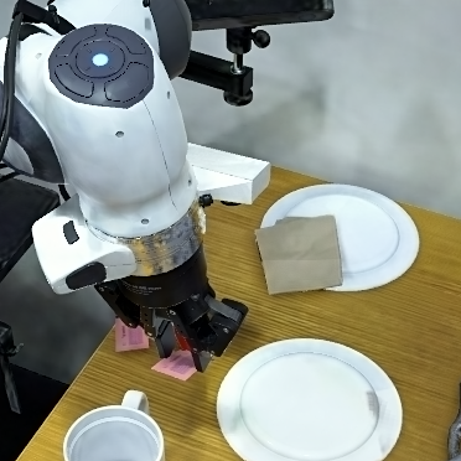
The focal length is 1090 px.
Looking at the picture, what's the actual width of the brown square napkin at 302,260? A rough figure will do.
Approx. 9 cm.
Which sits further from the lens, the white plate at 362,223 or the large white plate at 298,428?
The white plate.
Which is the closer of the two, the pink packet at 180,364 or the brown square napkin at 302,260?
The pink packet.
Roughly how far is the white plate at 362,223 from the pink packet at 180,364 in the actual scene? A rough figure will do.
Approx. 42 cm.
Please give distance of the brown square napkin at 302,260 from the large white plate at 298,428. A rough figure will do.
Approx. 24 cm.
